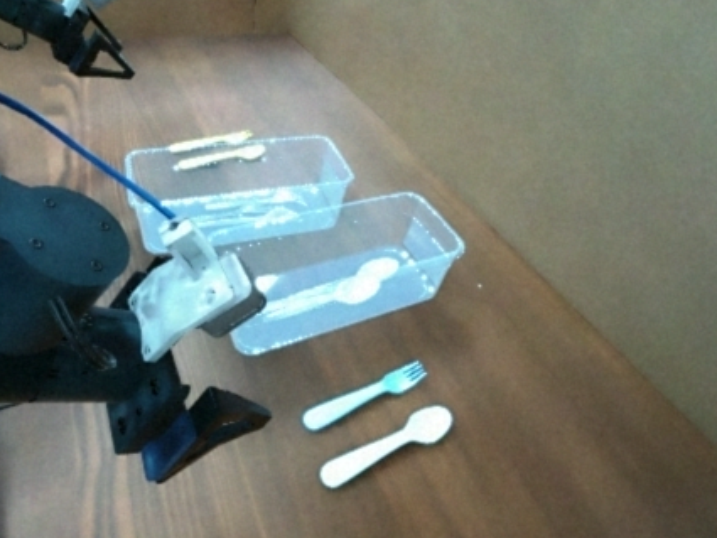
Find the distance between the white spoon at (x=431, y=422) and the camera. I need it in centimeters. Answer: 56.0 centimetres
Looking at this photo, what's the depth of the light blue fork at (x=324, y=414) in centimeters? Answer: 53.6 centimetres
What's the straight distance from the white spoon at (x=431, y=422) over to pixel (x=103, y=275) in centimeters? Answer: 43.6 centimetres
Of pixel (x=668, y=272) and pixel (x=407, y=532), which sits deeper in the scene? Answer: pixel (x=668, y=272)
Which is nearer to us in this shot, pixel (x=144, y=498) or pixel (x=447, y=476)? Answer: pixel (x=144, y=498)
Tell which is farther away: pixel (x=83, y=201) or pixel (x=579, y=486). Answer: pixel (x=579, y=486)
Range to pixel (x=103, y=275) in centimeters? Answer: 20.3 centimetres
